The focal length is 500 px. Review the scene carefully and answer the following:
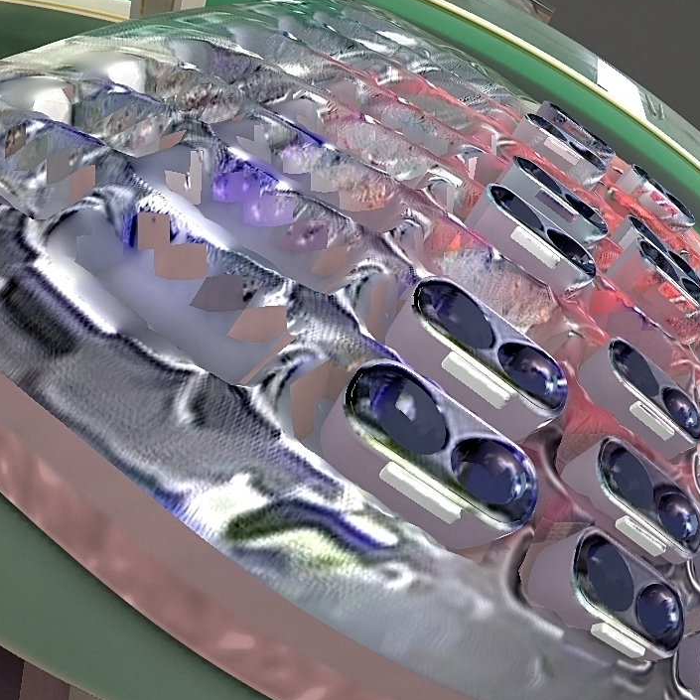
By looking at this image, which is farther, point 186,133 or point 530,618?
point 186,133

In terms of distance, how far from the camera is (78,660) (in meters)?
0.103

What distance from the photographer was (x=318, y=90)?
0.667 feet

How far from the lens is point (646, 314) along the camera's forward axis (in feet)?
0.645

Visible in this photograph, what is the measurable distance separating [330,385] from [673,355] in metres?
0.167

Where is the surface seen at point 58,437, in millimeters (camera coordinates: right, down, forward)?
(-66, 19, 98)

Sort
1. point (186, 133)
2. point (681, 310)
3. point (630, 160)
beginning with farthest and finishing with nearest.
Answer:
point (630, 160)
point (681, 310)
point (186, 133)

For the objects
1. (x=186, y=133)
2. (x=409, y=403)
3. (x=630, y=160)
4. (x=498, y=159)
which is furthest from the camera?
(x=630, y=160)

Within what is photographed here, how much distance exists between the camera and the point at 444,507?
0.104 metres

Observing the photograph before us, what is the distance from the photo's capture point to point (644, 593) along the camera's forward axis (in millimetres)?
116

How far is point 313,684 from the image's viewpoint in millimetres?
102

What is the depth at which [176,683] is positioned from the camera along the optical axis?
0.357 ft

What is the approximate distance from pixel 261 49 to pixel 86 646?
27.1 cm

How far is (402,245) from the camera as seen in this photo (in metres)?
0.155

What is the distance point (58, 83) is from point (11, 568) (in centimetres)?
17.0

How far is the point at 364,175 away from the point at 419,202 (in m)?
0.022

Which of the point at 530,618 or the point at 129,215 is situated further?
the point at 129,215

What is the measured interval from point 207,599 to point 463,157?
19.9cm

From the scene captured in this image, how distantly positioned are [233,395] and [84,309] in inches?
1.60

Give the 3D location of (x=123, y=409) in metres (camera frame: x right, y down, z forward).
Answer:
(-0.048, 0.012, 0.098)

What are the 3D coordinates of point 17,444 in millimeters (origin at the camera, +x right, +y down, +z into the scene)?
(-83, 23, 103)

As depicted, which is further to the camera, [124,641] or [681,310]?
[681,310]

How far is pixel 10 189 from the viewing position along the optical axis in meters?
0.130
